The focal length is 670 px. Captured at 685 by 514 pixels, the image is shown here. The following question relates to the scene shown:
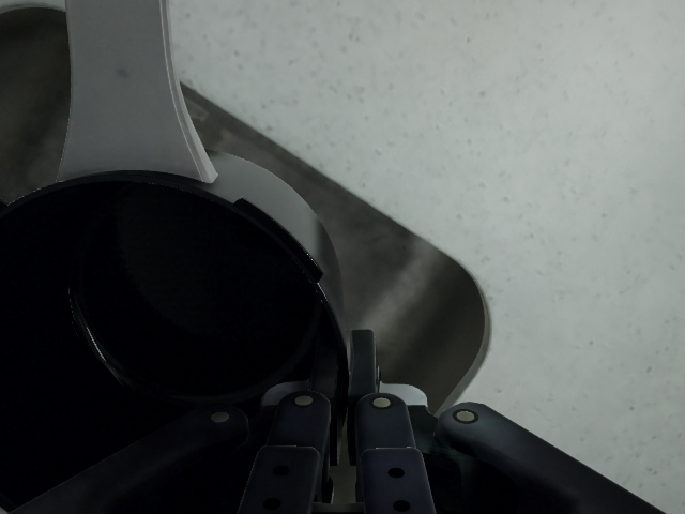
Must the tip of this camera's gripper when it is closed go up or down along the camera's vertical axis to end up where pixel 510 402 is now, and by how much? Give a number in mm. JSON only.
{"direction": "down", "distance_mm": 39}

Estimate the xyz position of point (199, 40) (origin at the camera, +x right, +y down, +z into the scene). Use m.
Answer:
(-0.057, -0.087, 0.271)

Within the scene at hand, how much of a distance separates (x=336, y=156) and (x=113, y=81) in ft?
0.433

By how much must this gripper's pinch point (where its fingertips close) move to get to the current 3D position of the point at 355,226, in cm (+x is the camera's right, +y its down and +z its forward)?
(0.8, -5.1, 24.6)

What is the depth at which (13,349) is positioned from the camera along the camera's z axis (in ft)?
0.719

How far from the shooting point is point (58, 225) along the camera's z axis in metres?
0.232

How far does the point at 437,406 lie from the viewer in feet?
1.139

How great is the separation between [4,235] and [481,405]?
137 mm

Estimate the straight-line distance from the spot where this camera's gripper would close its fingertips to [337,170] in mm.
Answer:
110

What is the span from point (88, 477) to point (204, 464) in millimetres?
26

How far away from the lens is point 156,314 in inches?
10.09

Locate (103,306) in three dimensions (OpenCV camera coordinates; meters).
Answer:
(-0.090, 0.019, 0.256)

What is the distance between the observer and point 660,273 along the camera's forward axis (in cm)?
30.0

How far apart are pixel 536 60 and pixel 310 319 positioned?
0.140 m

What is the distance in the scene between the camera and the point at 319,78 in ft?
0.903

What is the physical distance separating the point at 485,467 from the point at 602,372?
0.188m

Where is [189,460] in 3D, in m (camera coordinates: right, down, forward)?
(-0.031, 0.042, 0.138)

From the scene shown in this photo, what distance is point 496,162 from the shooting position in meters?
0.285

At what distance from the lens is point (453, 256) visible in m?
0.297

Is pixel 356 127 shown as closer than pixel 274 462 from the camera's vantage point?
No

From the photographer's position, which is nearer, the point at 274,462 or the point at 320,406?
the point at 274,462

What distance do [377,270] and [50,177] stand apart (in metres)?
0.219

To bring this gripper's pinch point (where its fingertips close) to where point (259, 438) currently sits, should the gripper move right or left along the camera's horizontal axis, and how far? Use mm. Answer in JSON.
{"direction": "left", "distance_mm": 20}

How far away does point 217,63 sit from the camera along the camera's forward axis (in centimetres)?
27.4

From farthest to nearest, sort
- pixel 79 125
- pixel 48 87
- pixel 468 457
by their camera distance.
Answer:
pixel 48 87
pixel 79 125
pixel 468 457

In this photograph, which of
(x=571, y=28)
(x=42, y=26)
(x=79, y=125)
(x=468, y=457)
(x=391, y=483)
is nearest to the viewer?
(x=391, y=483)
